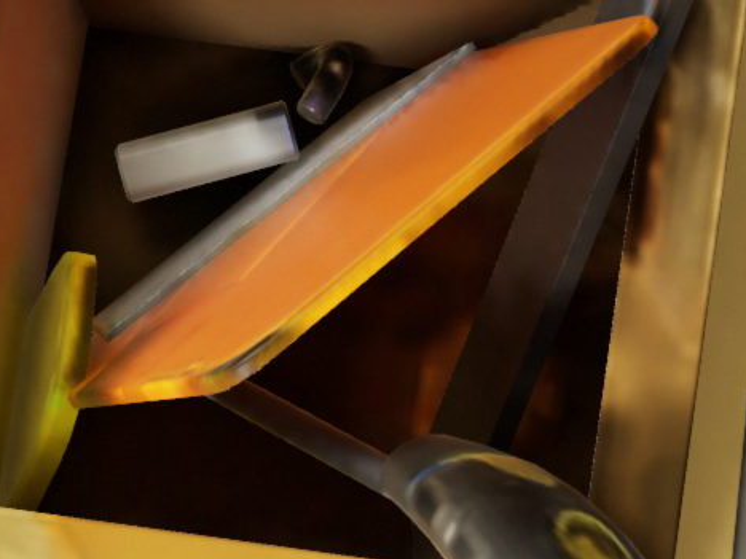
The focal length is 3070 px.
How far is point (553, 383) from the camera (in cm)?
56.8
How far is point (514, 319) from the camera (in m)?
0.521
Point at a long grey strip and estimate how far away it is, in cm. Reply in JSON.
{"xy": [150, 290], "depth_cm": 55.4}
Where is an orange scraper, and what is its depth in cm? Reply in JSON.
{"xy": [451, 117], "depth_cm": 50.9}
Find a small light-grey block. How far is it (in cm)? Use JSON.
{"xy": [252, 134], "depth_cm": 55.6}
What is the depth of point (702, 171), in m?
0.486
